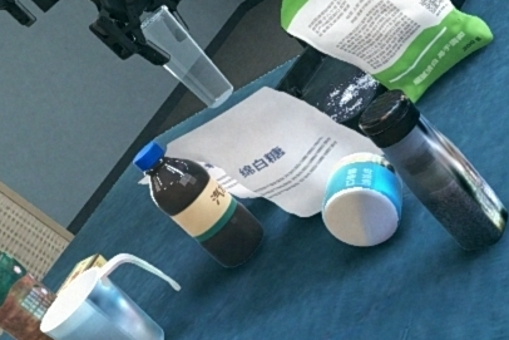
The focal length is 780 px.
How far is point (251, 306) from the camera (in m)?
0.73
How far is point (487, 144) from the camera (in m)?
0.66
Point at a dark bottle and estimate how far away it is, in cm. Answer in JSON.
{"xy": [181, 177], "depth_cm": 76.8}
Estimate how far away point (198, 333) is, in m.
0.76
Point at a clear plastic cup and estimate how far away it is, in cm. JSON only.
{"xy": [167, 34], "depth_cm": 98.8}
